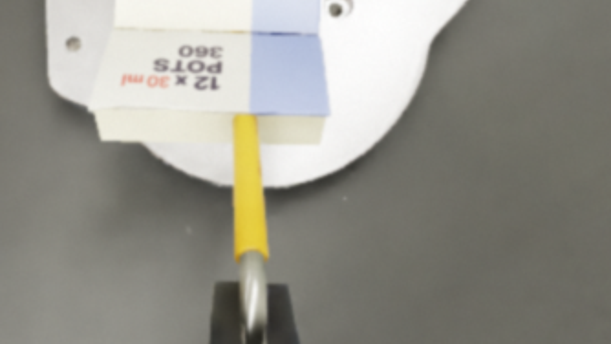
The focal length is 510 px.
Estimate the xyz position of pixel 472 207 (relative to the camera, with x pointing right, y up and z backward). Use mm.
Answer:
(75, -17, -254)

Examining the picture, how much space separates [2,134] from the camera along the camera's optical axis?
8.77 inches

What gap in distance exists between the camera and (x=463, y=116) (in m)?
0.257

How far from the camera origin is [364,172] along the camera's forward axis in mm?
247

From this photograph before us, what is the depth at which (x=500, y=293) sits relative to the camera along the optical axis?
252 mm

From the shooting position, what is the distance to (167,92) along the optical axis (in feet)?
0.490

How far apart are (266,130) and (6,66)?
5.96 inches

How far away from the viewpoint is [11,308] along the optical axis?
0.217m

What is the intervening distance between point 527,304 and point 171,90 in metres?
0.194

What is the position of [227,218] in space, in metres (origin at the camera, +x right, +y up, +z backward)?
(-0.038, -0.022, -0.236)

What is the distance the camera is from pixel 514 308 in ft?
0.828

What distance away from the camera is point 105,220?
22.7 cm

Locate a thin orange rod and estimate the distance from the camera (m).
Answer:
(246, 193), 0.126 m
